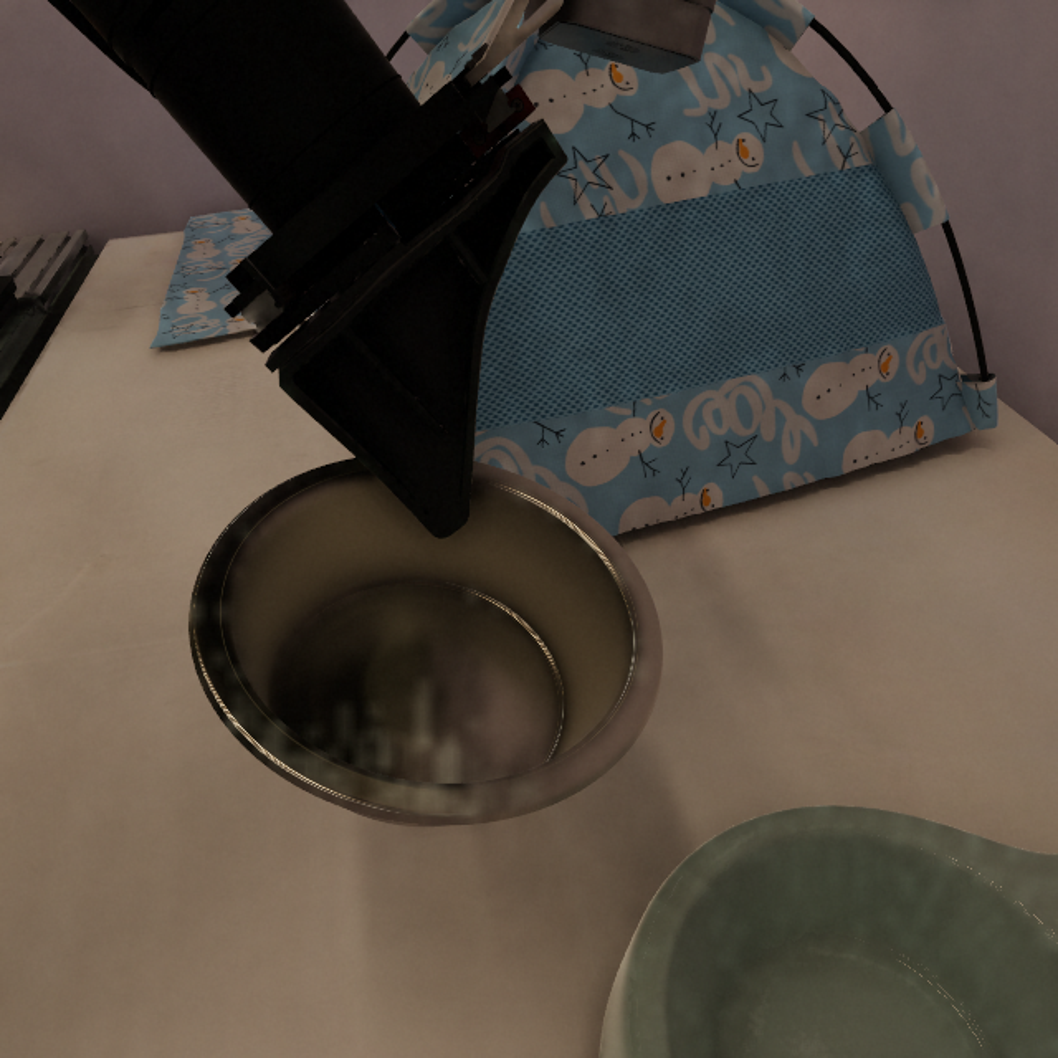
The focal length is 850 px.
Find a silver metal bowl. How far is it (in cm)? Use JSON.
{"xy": [323, 645], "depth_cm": 27.4}
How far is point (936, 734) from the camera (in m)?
0.370
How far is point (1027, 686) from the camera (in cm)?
38.7
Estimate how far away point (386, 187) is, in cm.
21.9
